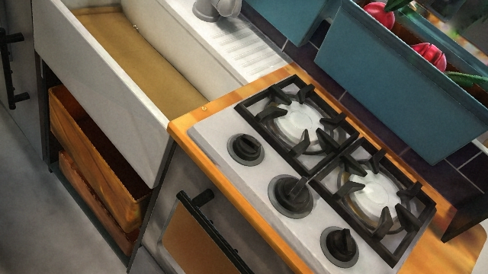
<question>I want to know how far the stove knob @ (289, 192) is from the camera. I need it in meters.</question>
<answer>Roughly 0.445 metres.</answer>
<question>Tell me if the stove knob @ (289, 192) would slide into a 0.092 metres opening without touching the sides. Reply YES or NO.</question>
<answer>YES.</answer>
